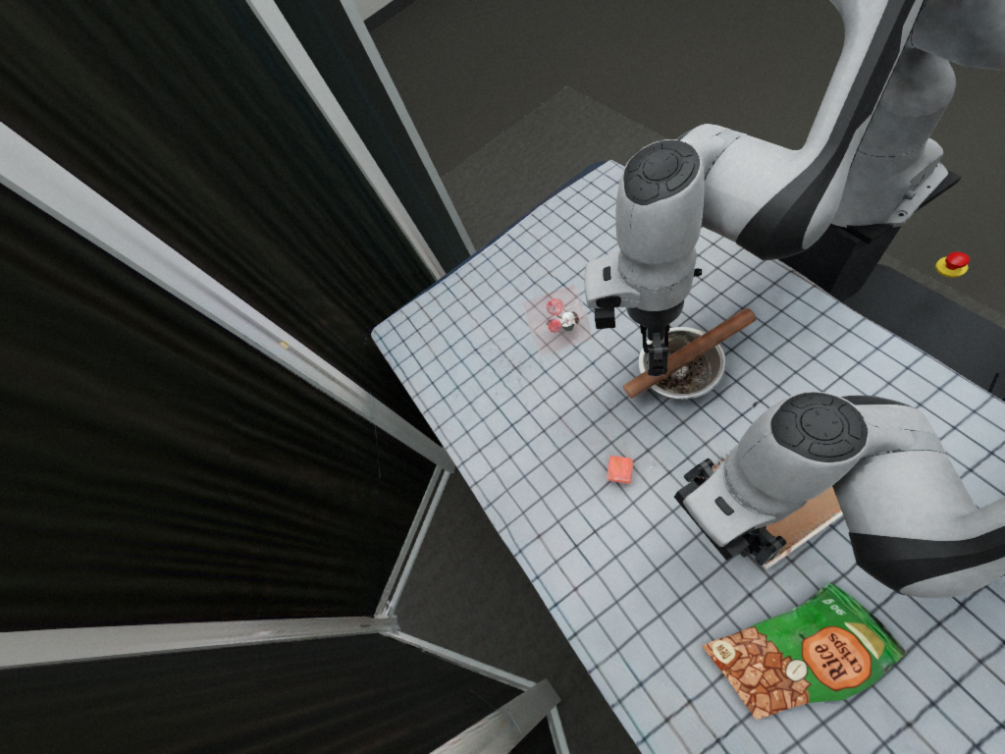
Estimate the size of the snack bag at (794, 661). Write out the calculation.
Real span ≈ 20.3 cm
Edges: (736, 691), (878, 620)
Apparent span = √((878 − 736)² + (691 − 620)²) = 159 px
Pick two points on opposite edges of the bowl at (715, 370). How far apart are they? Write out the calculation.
Real span ≈ 11.3 cm
Edges: (668, 396), (726, 360)
Apparent span = √((726 − 668)² + (396 − 360)²) = 68 px
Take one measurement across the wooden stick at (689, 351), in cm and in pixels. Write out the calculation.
Real span ≈ 25.2 cm
Edges: (625, 393), (753, 312)
Apparent span = √((753 − 625)² + (393 − 312)²) = 151 px
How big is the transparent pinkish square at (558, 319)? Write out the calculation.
Real span ≈ 10.9 cm
Edges: (530, 329), (585, 310)
Apparent span = √((585 − 530)² + (329 − 310)²) = 58 px
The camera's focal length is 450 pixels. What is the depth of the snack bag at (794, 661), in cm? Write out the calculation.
Depth = focal length × real span / apparent span = 450 × 20.3 / 159 = 57.5 cm
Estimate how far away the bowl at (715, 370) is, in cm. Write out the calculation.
Depth = focal length × real span / apparent span = 450 × 11.3 / 68 = 74.8 cm
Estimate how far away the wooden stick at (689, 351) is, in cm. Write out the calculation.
Depth = focal length × real span / apparent span = 450 × 25.2 / 151 = 75.1 cm
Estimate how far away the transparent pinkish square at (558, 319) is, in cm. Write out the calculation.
Depth = focal length × real span / apparent span = 450 × 10.9 / 58 = 84.6 cm
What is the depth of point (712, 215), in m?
0.475
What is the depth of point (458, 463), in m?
0.854
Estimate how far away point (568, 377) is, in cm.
86.9
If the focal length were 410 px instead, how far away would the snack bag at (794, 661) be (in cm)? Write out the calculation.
Depth = focal length × real span / apparent span = 410 × 20.3 / 159 = 52.3 cm
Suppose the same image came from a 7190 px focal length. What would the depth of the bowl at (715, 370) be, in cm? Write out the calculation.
Depth = focal length × real span / apparent span = 7190 × 11.3 / 68 = 1194.8 cm
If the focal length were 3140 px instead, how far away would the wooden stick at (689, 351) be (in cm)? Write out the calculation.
Depth = focal length × real span / apparent span = 3140 × 25.2 / 151 = 524.0 cm
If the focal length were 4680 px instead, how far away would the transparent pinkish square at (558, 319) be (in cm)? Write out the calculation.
Depth = focal length × real span / apparent span = 4680 × 10.9 / 58 = 879.5 cm
